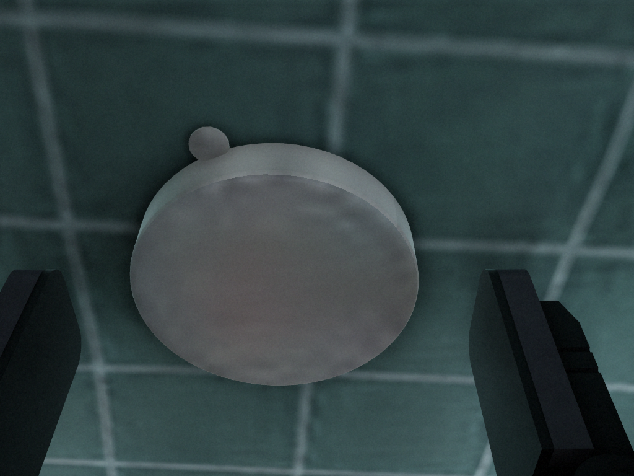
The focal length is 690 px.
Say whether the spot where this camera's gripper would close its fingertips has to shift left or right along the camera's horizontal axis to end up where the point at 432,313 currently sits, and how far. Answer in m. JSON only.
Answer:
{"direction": "right", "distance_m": 0.032}

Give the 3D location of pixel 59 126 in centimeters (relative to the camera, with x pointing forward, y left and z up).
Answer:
(11.4, 4.3, 1.8)

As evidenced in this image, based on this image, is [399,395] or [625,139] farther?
[399,395]

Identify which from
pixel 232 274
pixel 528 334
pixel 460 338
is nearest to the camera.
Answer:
pixel 528 334

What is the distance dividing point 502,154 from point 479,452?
88mm

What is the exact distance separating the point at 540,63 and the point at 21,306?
8.9 centimetres

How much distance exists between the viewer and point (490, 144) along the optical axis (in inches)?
4.61

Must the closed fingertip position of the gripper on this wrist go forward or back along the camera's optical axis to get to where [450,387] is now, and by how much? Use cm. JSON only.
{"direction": "forward", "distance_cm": 3.3}

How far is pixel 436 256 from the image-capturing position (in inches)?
5.22

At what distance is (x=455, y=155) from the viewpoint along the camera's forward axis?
118 millimetres

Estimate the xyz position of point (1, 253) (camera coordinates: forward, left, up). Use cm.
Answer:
(13.1, 6.0, -0.3)

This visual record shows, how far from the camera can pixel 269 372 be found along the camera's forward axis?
0.457 ft

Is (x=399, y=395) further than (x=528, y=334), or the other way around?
(x=399, y=395)

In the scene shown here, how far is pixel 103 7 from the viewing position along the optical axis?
10.2 centimetres

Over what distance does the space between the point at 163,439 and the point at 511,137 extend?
0.110 meters

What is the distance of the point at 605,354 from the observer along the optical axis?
0.150m

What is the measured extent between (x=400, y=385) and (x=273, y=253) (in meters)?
0.055

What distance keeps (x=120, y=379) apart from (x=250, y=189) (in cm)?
6.7

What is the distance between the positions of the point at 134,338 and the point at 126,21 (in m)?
0.069

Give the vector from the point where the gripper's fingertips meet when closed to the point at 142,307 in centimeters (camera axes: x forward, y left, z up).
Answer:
(0.4, 2.5, -0.2)

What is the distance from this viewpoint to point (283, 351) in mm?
135

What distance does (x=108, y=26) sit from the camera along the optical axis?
0.341ft

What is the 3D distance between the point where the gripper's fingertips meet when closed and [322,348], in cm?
1.7

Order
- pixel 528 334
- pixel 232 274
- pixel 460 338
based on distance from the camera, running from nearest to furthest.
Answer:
1. pixel 528 334
2. pixel 232 274
3. pixel 460 338

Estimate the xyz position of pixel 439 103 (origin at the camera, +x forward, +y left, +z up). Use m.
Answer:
(0.112, -0.020, 0.022)

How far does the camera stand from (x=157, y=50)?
4.18 inches

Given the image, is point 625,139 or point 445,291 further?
point 445,291
